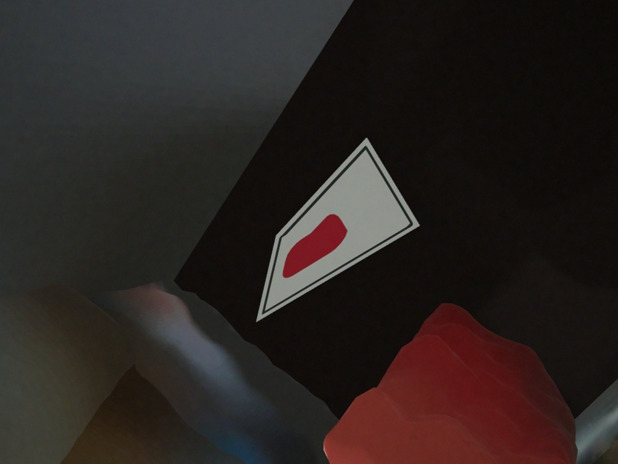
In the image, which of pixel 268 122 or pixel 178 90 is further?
pixel 268 122

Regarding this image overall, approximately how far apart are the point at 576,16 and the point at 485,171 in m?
0.082

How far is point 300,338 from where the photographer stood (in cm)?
35.8

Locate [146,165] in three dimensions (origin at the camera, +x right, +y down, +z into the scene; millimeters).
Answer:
(-69, -29, 256)

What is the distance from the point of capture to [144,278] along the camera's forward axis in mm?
343

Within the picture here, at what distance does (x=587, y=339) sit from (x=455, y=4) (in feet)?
0.591

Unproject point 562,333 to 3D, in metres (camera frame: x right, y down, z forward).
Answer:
(0.129, 0.052, 0.303)

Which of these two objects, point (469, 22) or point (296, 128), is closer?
point (469, 22)

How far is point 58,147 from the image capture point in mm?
200

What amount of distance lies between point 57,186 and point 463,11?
208 mm

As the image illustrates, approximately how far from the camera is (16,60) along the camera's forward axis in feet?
0.527

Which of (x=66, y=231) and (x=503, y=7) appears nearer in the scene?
(x=66, y=231)

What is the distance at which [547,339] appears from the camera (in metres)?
0.306

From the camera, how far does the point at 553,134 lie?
0.290 m

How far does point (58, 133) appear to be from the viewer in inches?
7.68

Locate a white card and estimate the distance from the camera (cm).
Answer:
[367,202], 32.7 cm

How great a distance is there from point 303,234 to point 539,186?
0.422 ft

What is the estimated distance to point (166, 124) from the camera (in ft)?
0.808
